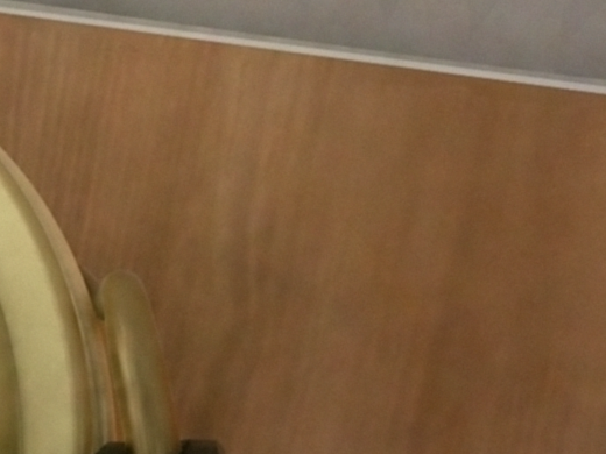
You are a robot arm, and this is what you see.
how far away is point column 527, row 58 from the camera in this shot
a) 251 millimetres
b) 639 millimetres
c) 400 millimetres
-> a
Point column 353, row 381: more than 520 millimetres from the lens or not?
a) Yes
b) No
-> b
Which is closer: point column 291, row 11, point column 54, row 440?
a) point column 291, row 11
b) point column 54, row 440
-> b
